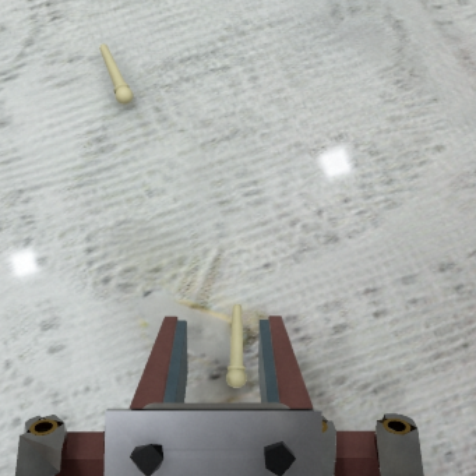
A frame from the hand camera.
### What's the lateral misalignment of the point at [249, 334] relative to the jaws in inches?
0.4 inches right

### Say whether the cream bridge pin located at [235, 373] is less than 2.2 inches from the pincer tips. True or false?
true

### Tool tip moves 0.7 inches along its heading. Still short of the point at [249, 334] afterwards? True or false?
true

